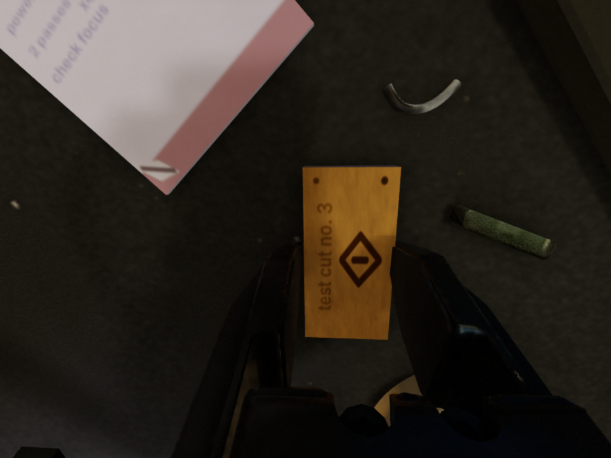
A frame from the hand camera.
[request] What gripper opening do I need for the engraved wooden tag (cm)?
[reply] Roughly 3.2cm.
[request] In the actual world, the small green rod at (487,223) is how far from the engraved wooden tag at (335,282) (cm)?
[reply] Roughly 6.1cm.
